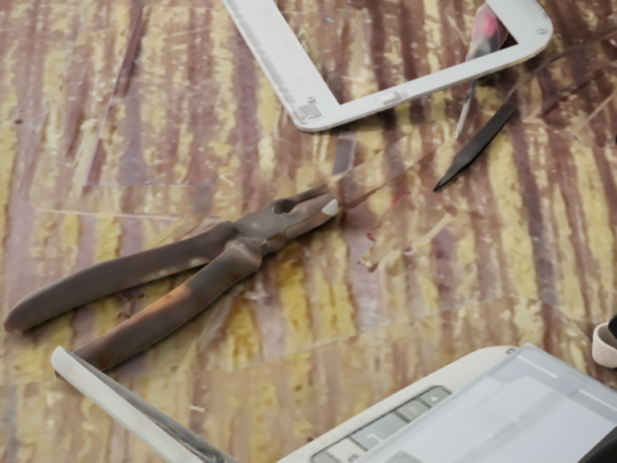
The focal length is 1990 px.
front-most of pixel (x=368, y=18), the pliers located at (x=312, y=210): The pliers located at (x=312, y=210).
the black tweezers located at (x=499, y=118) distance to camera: 1.26 m.
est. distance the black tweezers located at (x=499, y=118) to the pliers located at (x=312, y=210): 0.16 m.
